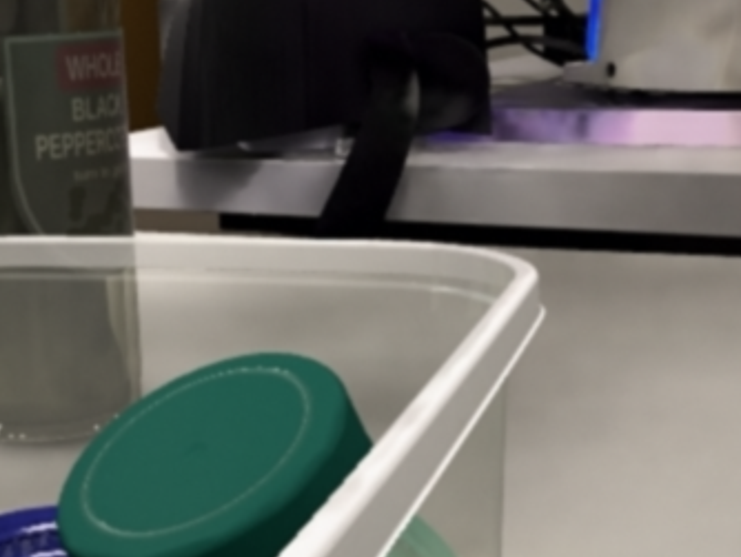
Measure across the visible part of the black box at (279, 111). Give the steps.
Physical size ≈ 14.9 cm
Endpoints: (157, 113), (490, 110)
Size in the image = √((490 − 157)² + (113 − 110)²) = 333 px
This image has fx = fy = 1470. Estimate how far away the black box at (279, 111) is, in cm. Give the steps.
Depth = focal length × physical size ÷ size in the image = 1470 × 14.9 ÷ 333 = 65.8 cm
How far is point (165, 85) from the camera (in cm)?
68.4
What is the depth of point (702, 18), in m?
0.629
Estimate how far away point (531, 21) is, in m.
0.826
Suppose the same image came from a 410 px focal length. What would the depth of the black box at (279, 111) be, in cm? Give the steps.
Depth = focal length × physical size ÷ size in the image = 410 × 14.9 ÷ 333 = 18.3 cm
